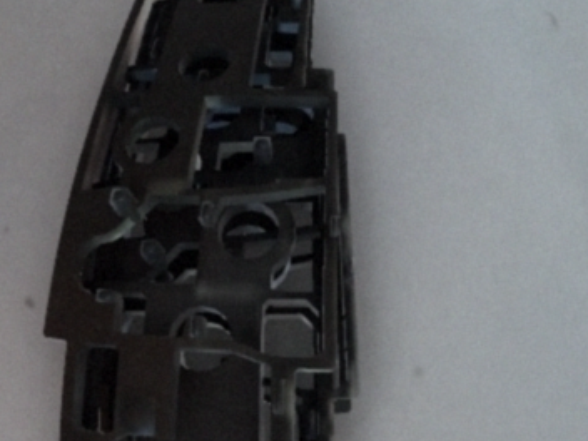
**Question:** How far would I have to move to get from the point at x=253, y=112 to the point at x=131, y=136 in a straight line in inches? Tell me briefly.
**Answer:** The 3D distance between the point at x=253, y=112 and the point at x=131, y=136 comes to 0.9 inches.

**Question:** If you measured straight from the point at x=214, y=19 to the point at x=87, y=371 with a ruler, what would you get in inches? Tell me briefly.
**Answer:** The 3D distance between the point at x=214, y=19 and the point at x=87, y=371 comes to 2.7 inches.

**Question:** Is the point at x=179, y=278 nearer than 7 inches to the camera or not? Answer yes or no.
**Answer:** Yes

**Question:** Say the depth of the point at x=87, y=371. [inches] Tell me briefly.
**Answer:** Along the camera's viewing axis, the point at x=87, y=371 is 2.6 inches out.

